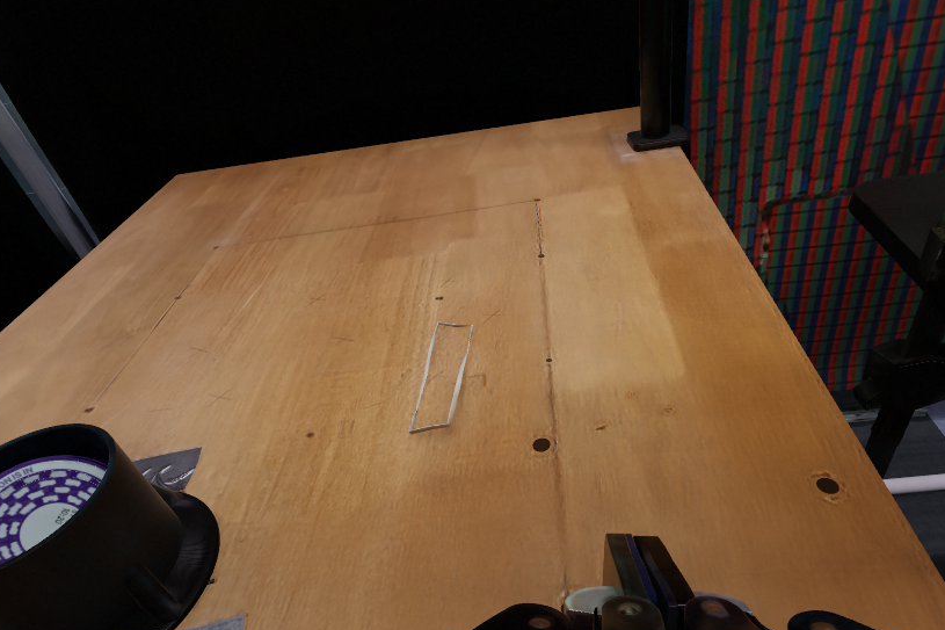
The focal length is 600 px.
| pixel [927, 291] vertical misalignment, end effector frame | Up 8 centimeters |
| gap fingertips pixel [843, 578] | 12 centimeters |
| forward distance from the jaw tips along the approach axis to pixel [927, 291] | 23 centimeters |
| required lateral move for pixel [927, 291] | Right |
